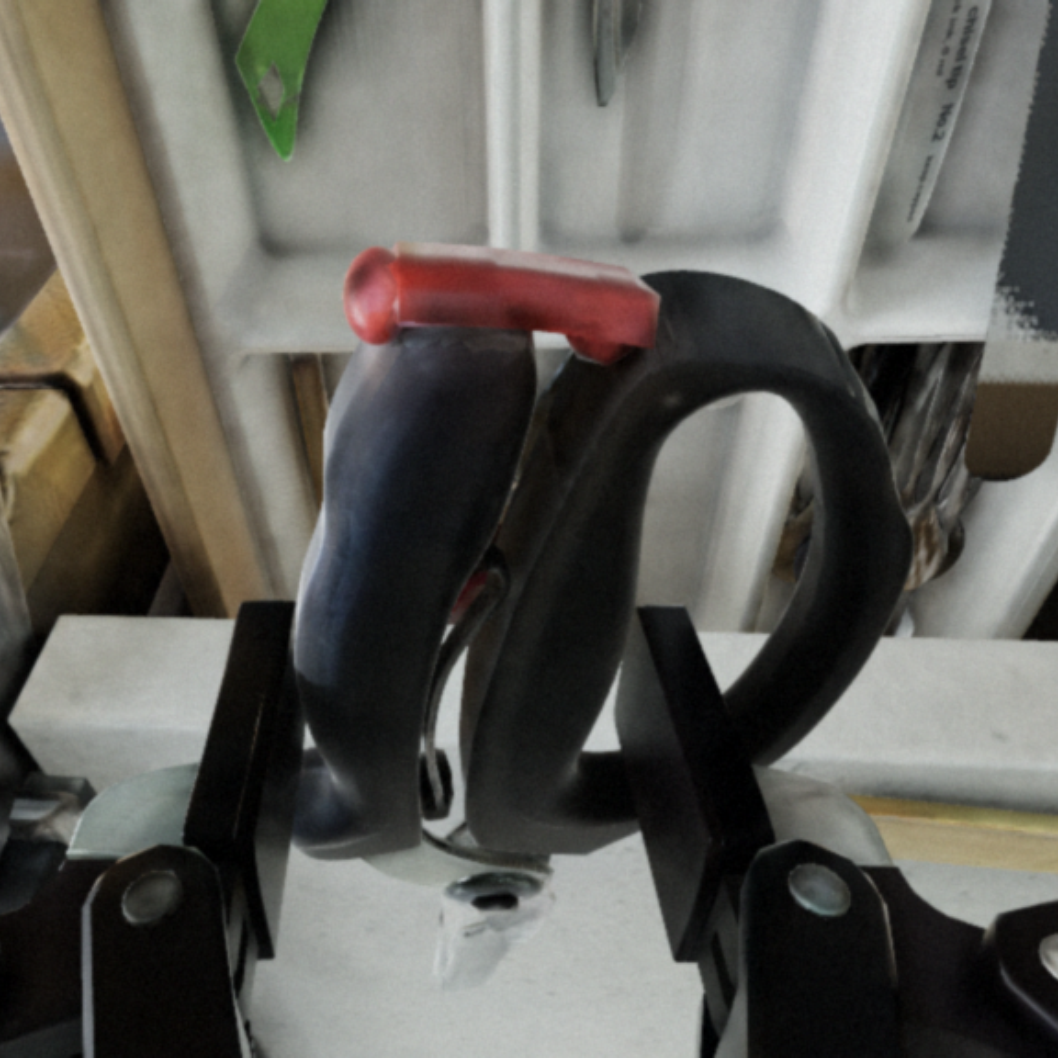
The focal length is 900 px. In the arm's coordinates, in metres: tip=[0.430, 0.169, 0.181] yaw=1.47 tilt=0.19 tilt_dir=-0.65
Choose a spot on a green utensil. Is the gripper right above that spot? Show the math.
Green utensil: pixel (263, 52)
Where the gripper would land: (502, 161)
Offset right in the image ~ -0.072 m
Offset up in the image ~ 0.013 m
Image right, in the arm's axes = (cos(yaw), sin(yaw)) = (cos(1.47), sin(1.47)) = (0.101, 0.995)
Image up, in the arm's axes = (-sin(yaw), cos(yaw)) = (-0.995, 0.101)
Move = offset right * image right + offset up * image up = -0.072 * (0.101, 0.995) + 0.013 * (-0.995, 0.101) = (-0.020, -0.070) m
New position = tip + move = (0.430, 0.169) + (-0.020, -0.070) = (0.410, 0.099) m
Length of the move = sqrt((-0.020)**2 + (-0.070)**2) = 0.073 m
Lined up (within 0.02 m)? 0.073 >= 0.02, so no
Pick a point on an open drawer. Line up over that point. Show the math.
Open drawer: pixel (136, 307)
Where the gripper would land: (502, 161)
Offset right in the image ~ -0.095 m
Offset up in the image ~ -0.031 m
Image right, in the arm's axes = (cos(yaw), sin(yaw)) = (cos(1.47), sin(1.47)) = (0.101, 0.995)
Image up, in the arm's axes = (-sin(yaw), cos(yaw)) = (-0.995, 0.101)
Move = offset right * image right + offset up * image up = -0.095 * (0.101, 0.995) + (-0.031) * (-0.995, 0.101) = (0.021, -0.098) m
New position = tip + move = (0.430, 0.169) + (0.021, -0.098) = (0.451, 0.071) m
Length of the move = sqrt(0.021**2 + (-0.098)**2) = 0.100 m
Lined up before the move (within 0.02 m)? 0.100 >= 0.02, so no
